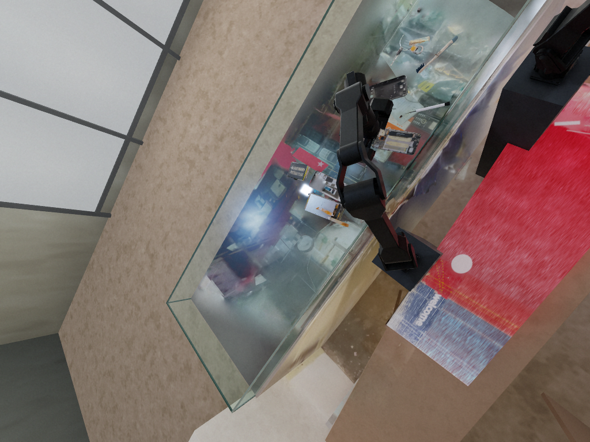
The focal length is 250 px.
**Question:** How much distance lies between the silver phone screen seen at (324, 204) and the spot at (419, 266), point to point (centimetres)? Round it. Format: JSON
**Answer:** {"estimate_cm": 37}

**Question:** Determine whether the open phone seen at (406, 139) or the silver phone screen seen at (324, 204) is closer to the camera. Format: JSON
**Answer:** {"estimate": "open phone"}

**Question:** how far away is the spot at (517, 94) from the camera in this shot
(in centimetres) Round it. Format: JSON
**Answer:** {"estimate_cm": 68}

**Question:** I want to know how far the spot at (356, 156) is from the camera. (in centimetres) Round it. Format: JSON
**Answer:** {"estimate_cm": 47}

